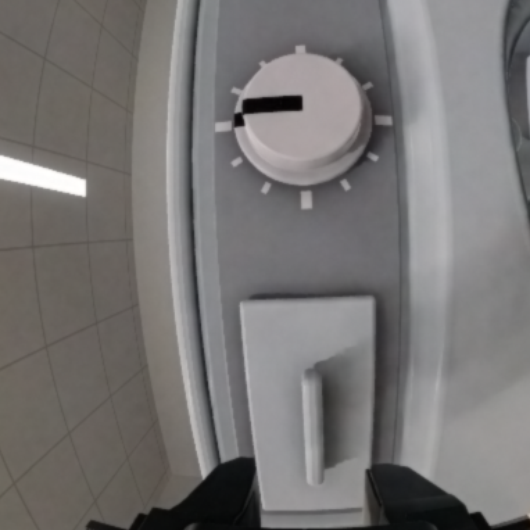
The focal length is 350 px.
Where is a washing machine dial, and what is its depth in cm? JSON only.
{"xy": [285, 125], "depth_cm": 10.2}
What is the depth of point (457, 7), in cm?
9.8
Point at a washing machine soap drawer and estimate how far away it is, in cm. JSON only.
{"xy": [294, 405], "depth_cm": 12.8}
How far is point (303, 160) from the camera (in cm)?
10.4
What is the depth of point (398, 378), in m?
0.132
